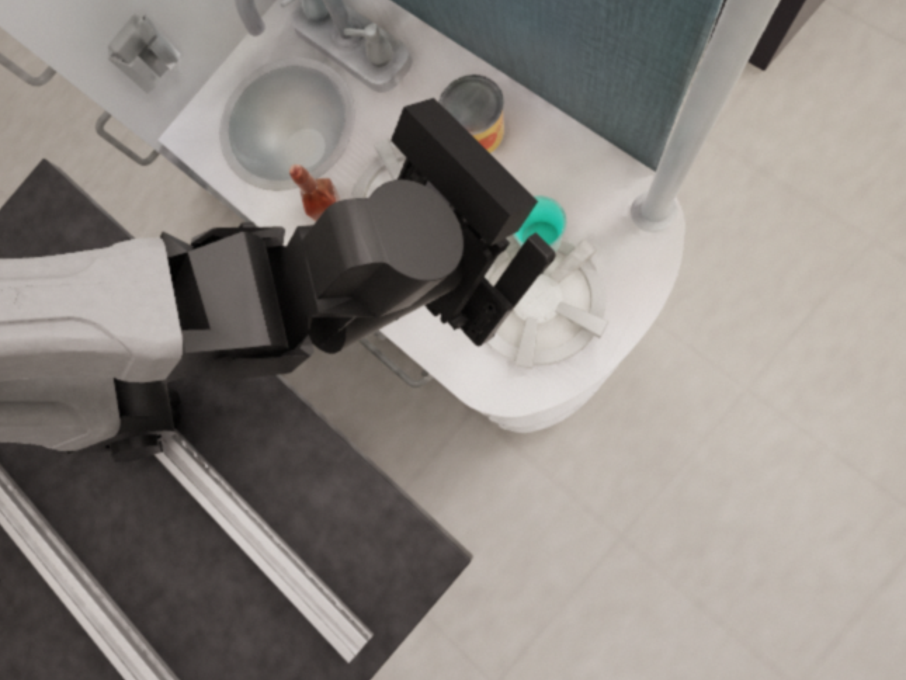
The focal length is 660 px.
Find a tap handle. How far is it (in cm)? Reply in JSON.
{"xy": [374, 45], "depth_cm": 68.4}
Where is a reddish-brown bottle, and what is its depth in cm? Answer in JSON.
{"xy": [320, 200], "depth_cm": 65.6}
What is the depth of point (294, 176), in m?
0.610
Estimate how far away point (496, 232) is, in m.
0.359
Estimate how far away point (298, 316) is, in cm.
37.0
